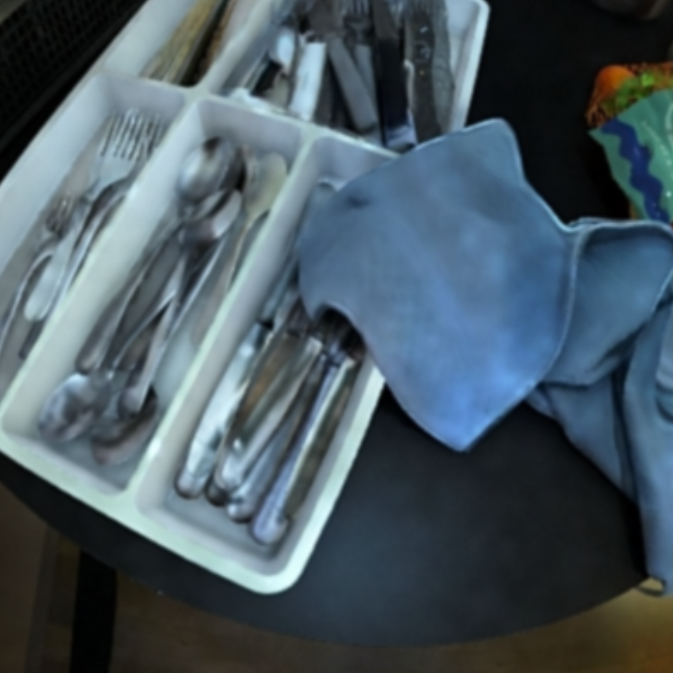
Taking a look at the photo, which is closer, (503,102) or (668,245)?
(668,245)

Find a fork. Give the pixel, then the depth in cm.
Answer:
[38, 306], 32.5 cm

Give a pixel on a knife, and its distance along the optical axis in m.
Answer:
(268,523), 0.296 m

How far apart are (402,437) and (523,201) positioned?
172mm

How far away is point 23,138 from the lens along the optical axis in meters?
0.379

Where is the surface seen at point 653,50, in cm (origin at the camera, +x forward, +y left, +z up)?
(49.9, -39.0, 30.9)

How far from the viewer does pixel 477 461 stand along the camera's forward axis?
0.333 m

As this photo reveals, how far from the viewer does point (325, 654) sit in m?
0.919

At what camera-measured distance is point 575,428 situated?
1.088ft

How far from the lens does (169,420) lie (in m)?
0.277

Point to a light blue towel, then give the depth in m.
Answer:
(509, 313), 0.289 m

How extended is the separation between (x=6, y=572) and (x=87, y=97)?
3.196 feet

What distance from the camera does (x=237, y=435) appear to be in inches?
12.26

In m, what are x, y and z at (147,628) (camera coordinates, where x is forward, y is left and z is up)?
(0.893, 0.331, -0.575)

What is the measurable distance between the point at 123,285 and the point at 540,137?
362 mm

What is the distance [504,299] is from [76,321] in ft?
0.832

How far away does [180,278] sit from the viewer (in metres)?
0.337

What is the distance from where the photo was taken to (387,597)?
0.988 feet

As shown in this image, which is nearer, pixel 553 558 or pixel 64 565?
pixel 553 558

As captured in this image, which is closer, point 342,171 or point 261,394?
point 261,394
